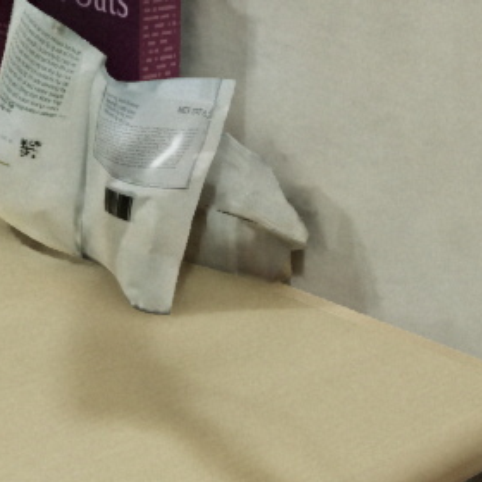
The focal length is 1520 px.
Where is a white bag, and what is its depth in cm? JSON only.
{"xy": [23, 111], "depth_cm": 124.7}
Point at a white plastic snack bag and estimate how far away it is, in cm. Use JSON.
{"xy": [133, 143], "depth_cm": 120.4}
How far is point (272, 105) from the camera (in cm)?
128.5
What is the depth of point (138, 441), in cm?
101.9
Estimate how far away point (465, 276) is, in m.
1.22
